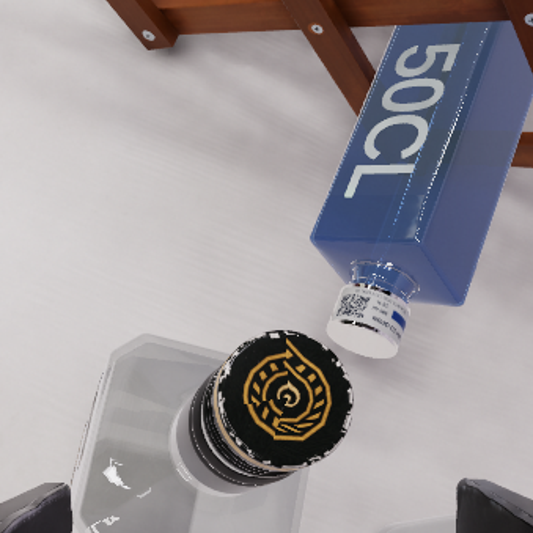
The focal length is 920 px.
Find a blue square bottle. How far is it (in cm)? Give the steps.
Location: (428, 102)
Edge pixels: (353, 127), (505, 178)
Size in pixels = sqrt((505 - 353)^2 + (178 - 127)^2) = 160 px
Real size ≈ 7.8 cm
Depth = focal length * real size / size in pixels = 920 * 7.8 / 160 = 44.9 cm
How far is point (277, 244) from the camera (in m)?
0.497
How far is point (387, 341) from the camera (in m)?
0.407
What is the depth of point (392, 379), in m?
0.495
